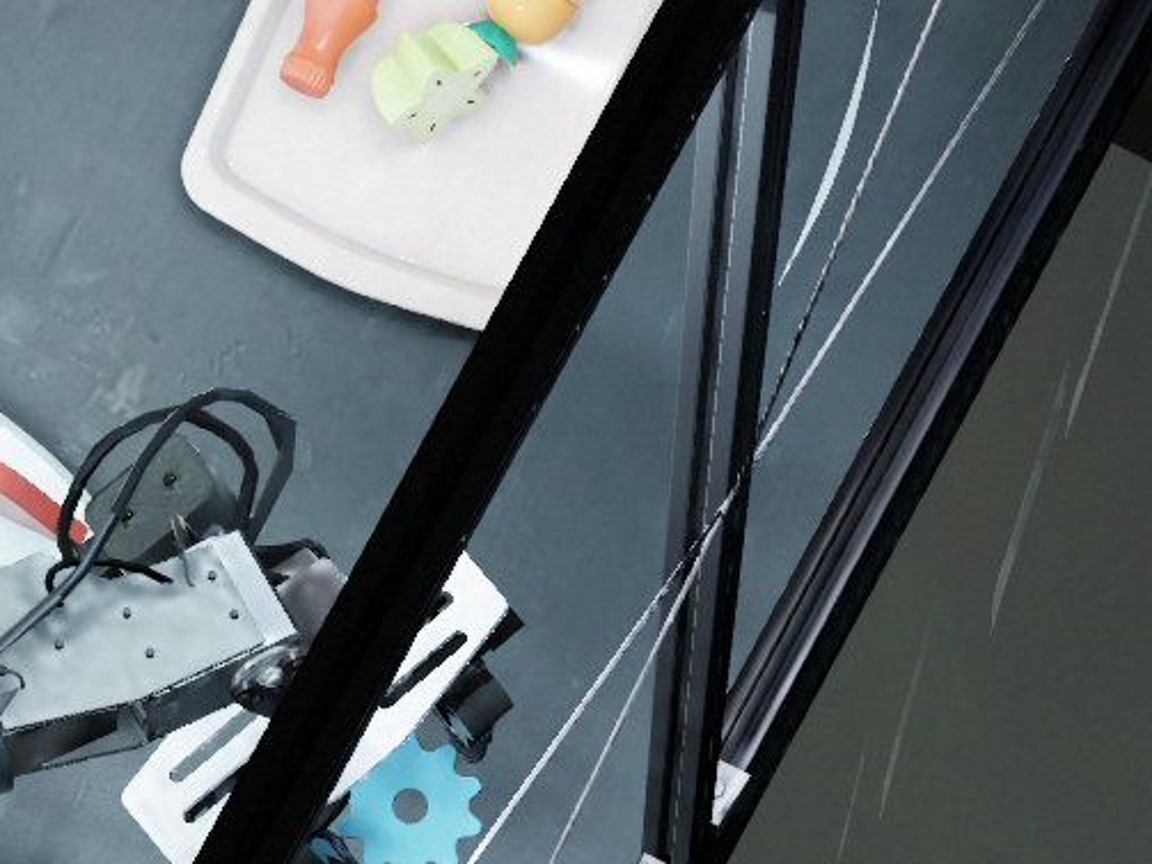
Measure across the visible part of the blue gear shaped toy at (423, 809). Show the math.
Physical size ≈ 4.8 cm
Endpoints: (362, 863), (461, 777)
Apparent size = √((461 - 362)² + (863 - 777)²) = 131 px
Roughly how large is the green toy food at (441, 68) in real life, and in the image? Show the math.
Physical size ≈ 4.7 cm
Endpoints: (380, 110), (483, 40)
Apparent size = √((483 - 380)² + (110 - 40)²) = 125 px
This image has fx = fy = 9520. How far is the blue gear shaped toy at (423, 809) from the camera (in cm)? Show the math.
Distance = focal length × physical size / apparent size = 9520 × 4.8 / 131 = 348.8 cm
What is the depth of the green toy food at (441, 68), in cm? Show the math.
Distance = focal length × physical size / apparent size = 9520 × 4.7 / 125 = 358.0 cm
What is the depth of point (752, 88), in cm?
248.7
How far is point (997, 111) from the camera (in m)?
3.639
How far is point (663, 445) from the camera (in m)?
3.613
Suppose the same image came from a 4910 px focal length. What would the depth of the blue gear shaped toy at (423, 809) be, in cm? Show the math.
Distance = focal length × physical size / apparent size = 4910 × 4.8 / 131 = 179.9 cm
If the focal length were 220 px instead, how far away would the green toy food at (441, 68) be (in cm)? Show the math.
Distance = focal length × physical size / apparent size = 220 × 4.7 / 125 = 8.3 cm
